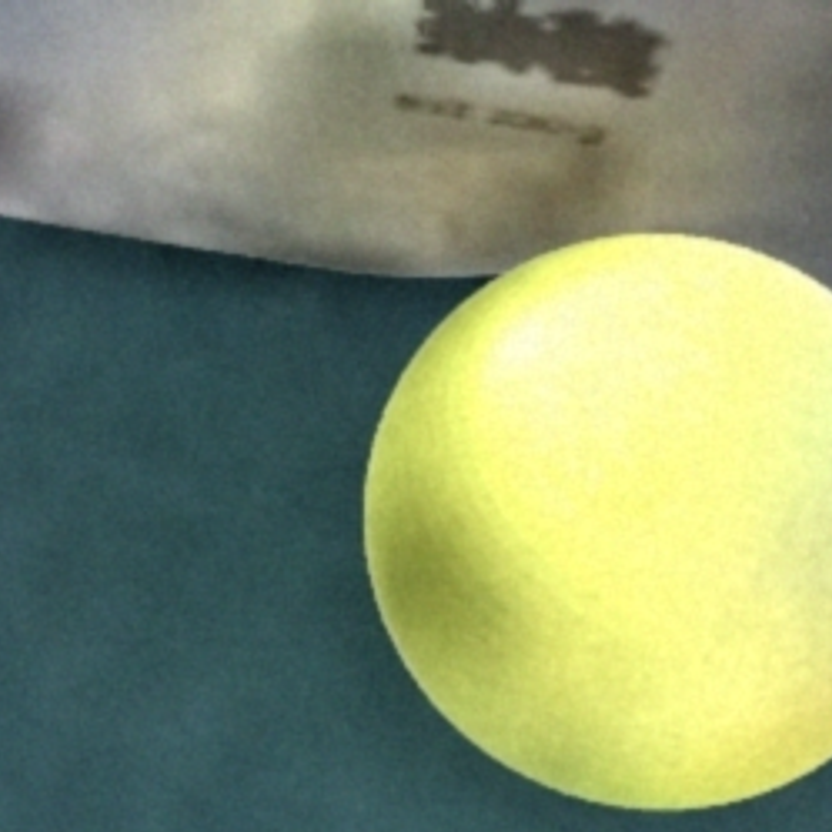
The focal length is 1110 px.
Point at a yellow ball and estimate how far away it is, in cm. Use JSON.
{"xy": [676, 422], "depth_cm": 10.1}
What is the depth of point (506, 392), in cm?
10.9
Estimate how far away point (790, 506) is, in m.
0.100
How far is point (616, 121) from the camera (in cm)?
15.3
